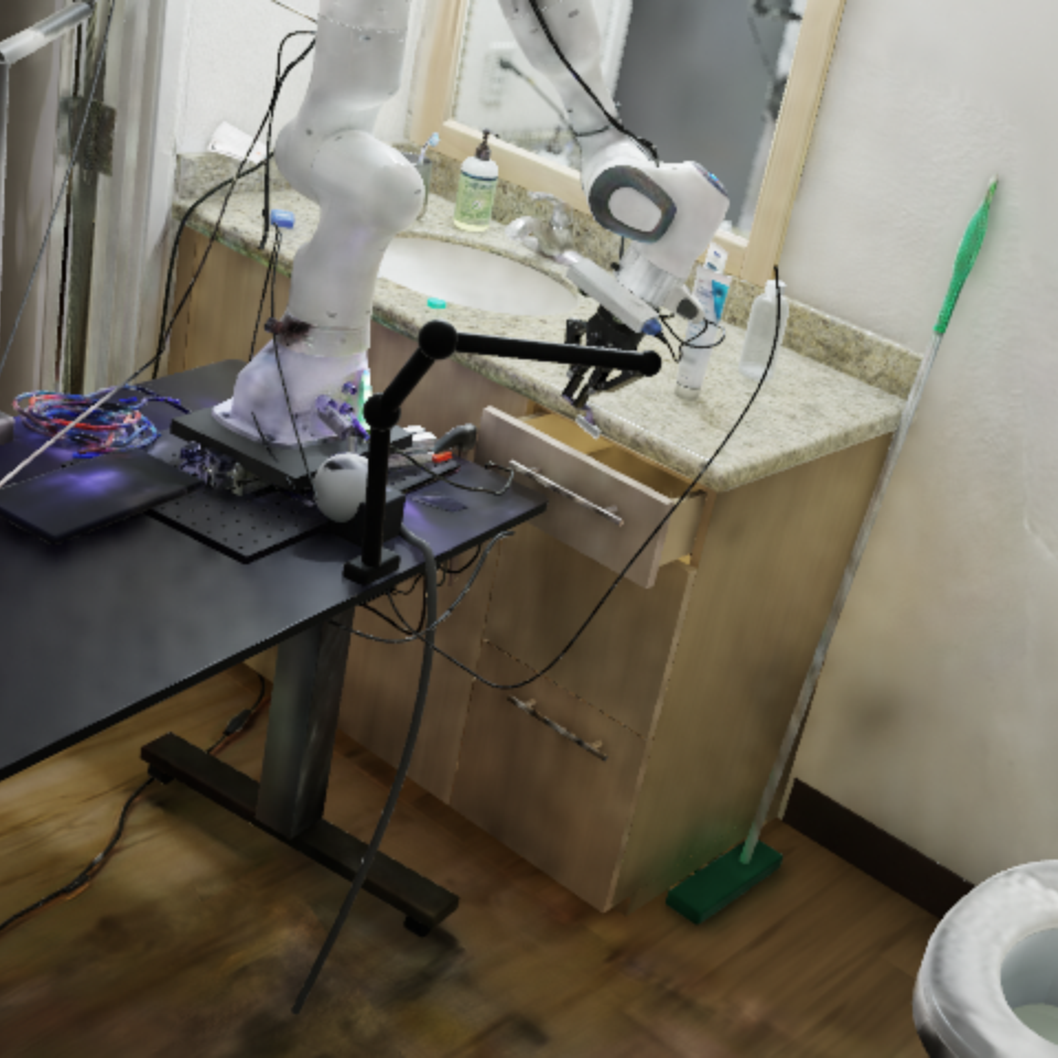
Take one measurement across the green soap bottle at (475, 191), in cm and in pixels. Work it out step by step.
Physical size ≈ 12.8 cm
Opposite edges: (469, 231), (481, 161)
Size in pixels = √((481 - 469)² + (231 - 161)²) = 71 px
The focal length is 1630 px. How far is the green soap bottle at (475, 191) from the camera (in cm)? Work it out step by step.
Distance from the camera = focal length · physical size / size in pixels = 1630 · 12.8 / 71 = 293.9 cm
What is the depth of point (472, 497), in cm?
225.2
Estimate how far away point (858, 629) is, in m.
2.81
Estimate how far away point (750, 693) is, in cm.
267.5
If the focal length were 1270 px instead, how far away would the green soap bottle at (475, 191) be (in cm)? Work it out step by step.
Distance from the camera = focal length · physical size / size in pixels = 1270 · 12.8 / 71 = 229.0 cm
